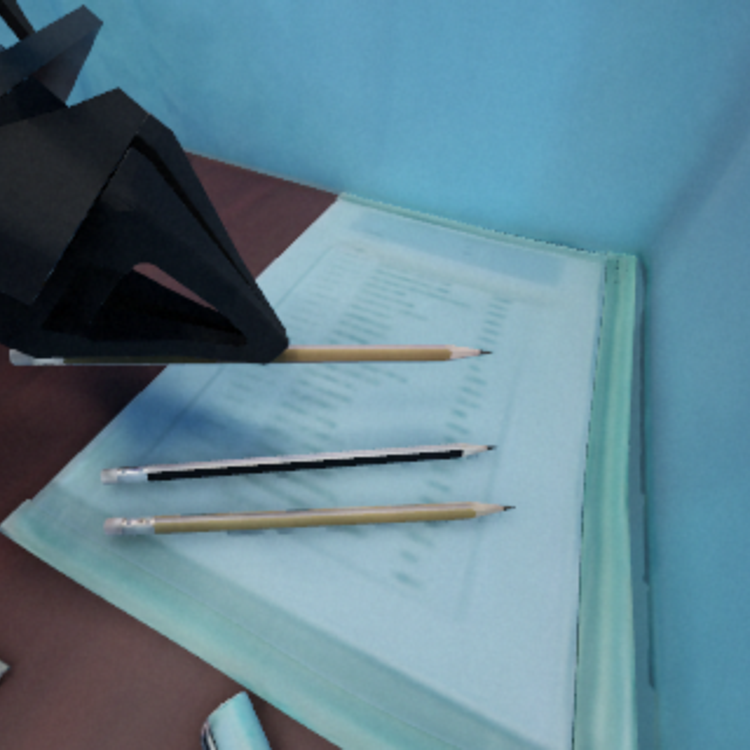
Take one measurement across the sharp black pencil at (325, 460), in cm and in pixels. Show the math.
True size ~ 17.2 cm
Endpoints: (101, 476), (494, 449)
Apparent size = sqrt((494 - 101)**2 + (476 - 449)**2) = 394 px
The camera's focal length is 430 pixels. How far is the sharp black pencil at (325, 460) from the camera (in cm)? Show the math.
Depth = focal length * true size / apparent size = 430 * 17.2 / 394 = 18.8 cm
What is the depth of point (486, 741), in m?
0.13
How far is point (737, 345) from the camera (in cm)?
16.8
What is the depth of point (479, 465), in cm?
19.7
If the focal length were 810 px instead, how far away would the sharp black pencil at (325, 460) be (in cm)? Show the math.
Depth = focal length * true size / apparent size = 810 * 17.2 / 394 = 35.4 cm
